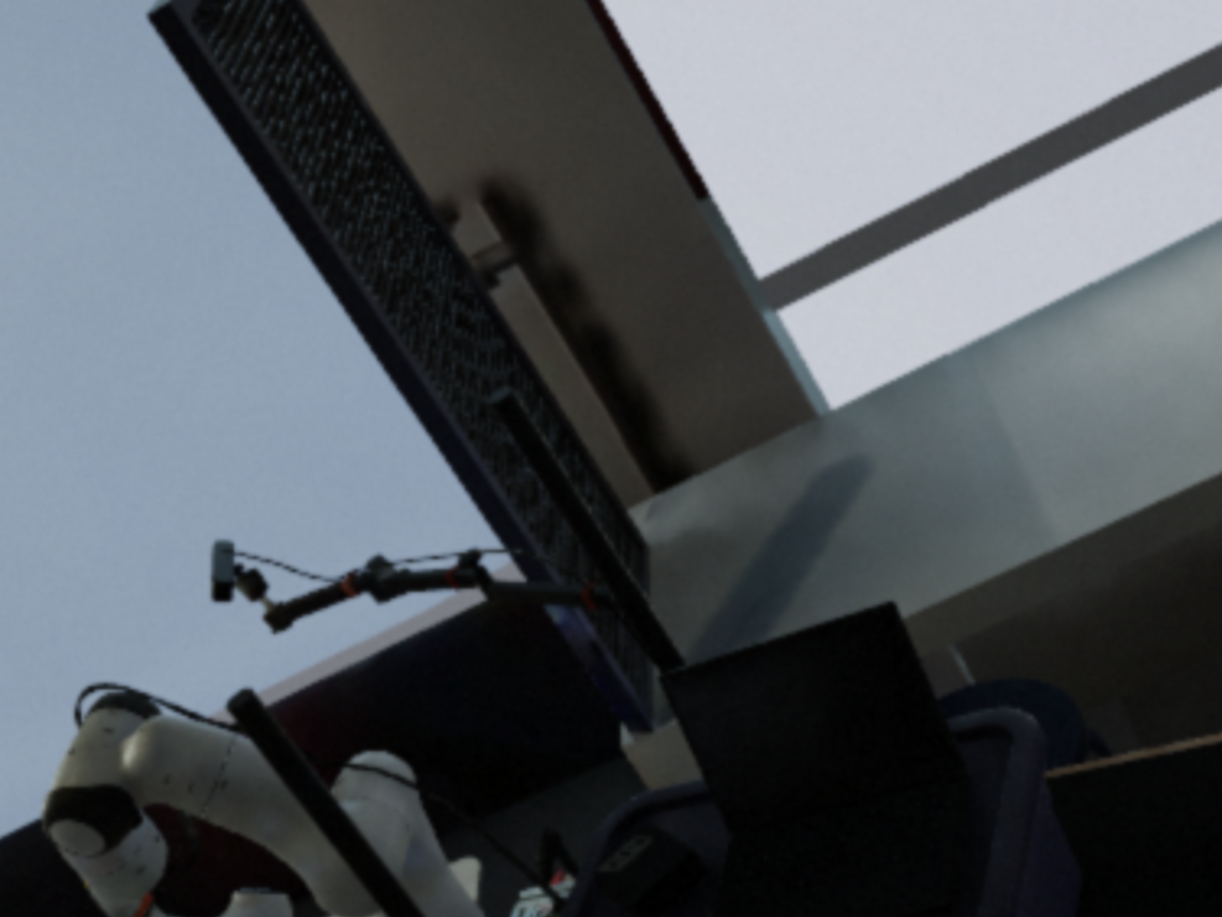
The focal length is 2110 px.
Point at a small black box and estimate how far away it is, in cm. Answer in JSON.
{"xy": [658, 882], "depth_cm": 242.8}
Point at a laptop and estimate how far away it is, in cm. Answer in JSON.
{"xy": [869, 856], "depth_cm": 229.6}
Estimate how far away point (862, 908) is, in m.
2.23
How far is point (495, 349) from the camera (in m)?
3.36
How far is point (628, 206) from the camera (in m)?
3.54
